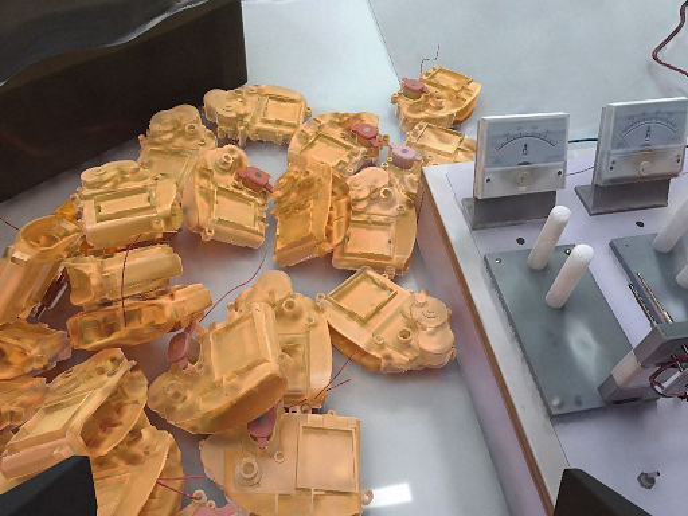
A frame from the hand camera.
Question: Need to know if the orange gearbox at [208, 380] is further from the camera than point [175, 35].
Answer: No.

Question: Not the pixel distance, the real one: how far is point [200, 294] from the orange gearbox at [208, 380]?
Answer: 6.9 centimetres.

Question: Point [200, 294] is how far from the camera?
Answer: 39.5 centimetres.

